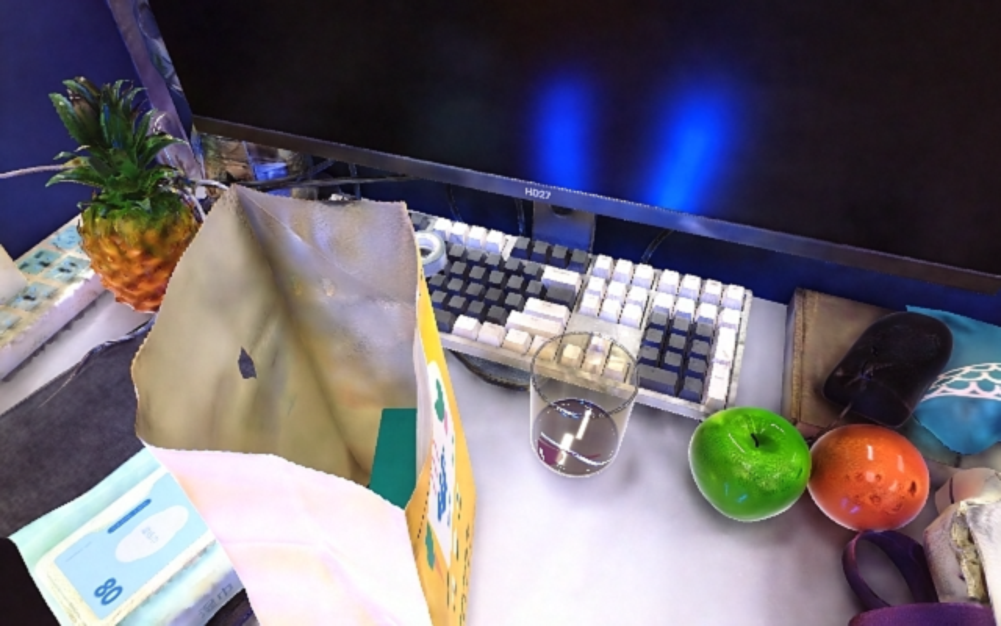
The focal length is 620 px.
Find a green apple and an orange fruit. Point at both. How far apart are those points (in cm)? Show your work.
Green apple: at (757, 446), depth ≈ 42.9 cm
Orange fruit: at (848, 473), depth ≈ 41.5 cm
Gap across the image ≈ 5.7 cm
Depth gap = 42.9 − 41.5 = 1.4 cm
Total distance = √(gap across the image² + depth gap²) = √(5.7² + 1.4²) = 5.9 cm
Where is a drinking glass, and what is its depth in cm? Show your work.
Position in the image: (579, 402)
Edges: (584, 331), (584, 477)
Apparent size = 477 − 331 = 146 px
True size ≈ 11.3 cm
Depth = focal length × true size ÷ apparent size = 620 × 11.3 ÷ 146 = 48.0 cm
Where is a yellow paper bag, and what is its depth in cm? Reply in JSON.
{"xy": [308, 542], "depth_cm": 23.3}
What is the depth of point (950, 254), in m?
0.387
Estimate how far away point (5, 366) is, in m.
0.549
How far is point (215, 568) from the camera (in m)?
0.371
